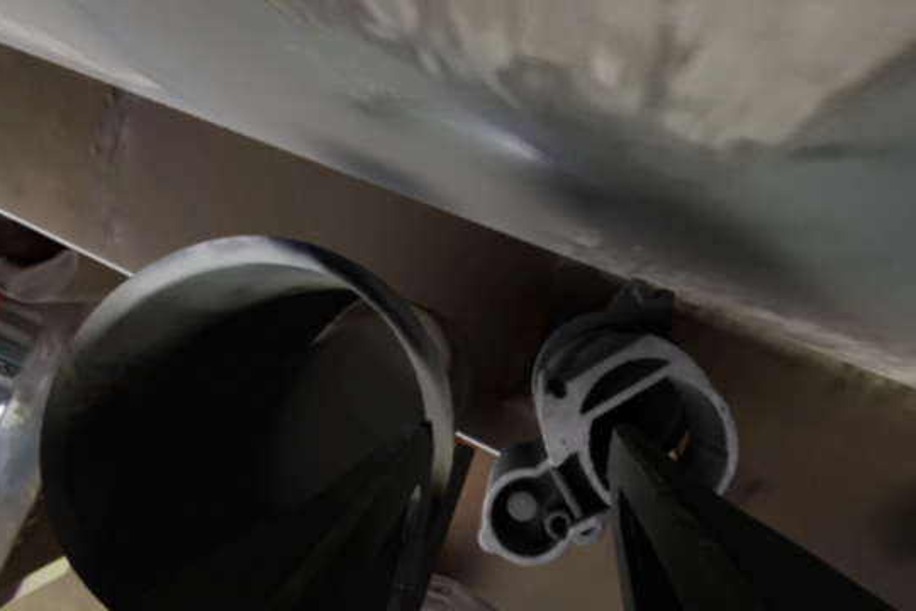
For alignment with the point at (x=128, y=482), would you move the gripper left or right? Answer: left
Report the horizontal and vertical correction that brings the gripper in line with the point at (x=177, y=506). [cm] Digits only. Use signs: + is right and up. Answer: [-12, -5]
How far apart are the jaw tips and the point at (x=146, y=413) (cm)? Digits only. Answer: 13
Suppose you drive the end effector forward by 4 centimetres. Would you still come up short of the point at (x=177, y=506)? Answer: No
